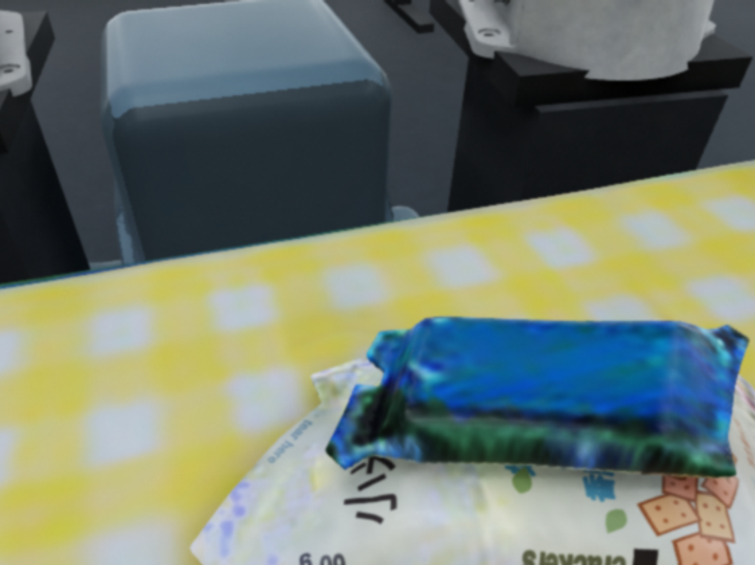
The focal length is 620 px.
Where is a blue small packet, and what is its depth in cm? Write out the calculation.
Location: (542, 401)
Edge pixels: (352, 392), (733, 400)
Apparent size = √((733 − 352)² + (400 − 392)²) = 381 px
Real size ≈ 10.6 cm
Depth = focal length × real size / apparent size = 620 × 10.6 / 381 = 17.2 cm
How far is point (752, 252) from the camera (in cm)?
30.3
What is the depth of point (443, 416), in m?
0.16
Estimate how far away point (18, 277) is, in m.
0.44
